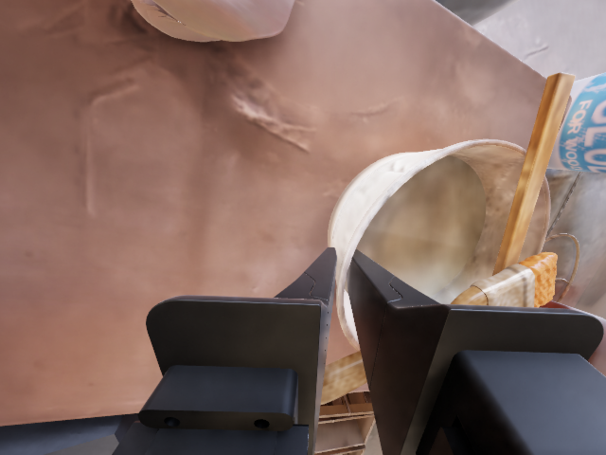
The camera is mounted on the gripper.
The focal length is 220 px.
**Question:** How big is the depth gap between the point at [13, 428] and the point at [377, 283]?
**Answer:** about 177 millimetres

**Question:** Looking at this photo, what's the depth of the point at [23, 446]?
**Answer:** about 227 millimetres

**Question:** What's the as-the-crow-flies distance from the point at [377, 283] to the point at [344, 382]?
**Answer:** about 61 millimetres

**Question:** distance camera the point at [597, 129]
**Answer:** about 482 millimetres

**Question:** I want the one farther from the camera, the point at [285, 9] or the point at [333, 419].
**Answer:** the point at [333, 419]

